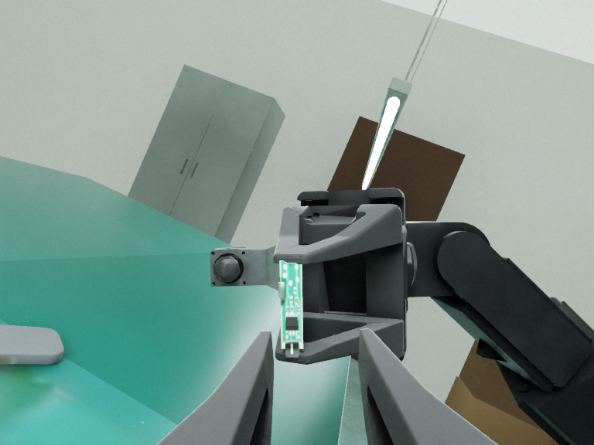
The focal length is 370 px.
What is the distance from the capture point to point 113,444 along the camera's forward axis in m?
0.27

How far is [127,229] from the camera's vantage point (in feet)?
3.07

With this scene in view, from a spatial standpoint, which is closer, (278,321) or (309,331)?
(309,331)

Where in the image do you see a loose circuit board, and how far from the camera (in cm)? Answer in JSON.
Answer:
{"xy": [291, 327], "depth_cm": 14.3}

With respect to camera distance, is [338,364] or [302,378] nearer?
[302,378]

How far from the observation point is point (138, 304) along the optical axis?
52.2 centimetres

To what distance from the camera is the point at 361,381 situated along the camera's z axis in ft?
0.34

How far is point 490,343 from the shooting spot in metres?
0.31

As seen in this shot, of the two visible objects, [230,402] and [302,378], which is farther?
[302,378]

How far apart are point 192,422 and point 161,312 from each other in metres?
0.51

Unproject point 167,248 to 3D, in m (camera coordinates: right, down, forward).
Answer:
(-0.323, 0.065, 0.926)

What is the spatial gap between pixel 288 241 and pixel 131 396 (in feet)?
0.84

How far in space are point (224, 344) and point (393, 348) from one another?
14.72 inches

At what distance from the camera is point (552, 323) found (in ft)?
0.95

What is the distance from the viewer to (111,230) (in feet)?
2.83

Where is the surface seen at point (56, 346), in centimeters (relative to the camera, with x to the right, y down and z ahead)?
(-21.2, 10.9, 32.7)

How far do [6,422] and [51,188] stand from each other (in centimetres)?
96.0

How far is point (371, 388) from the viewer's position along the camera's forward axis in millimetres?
87
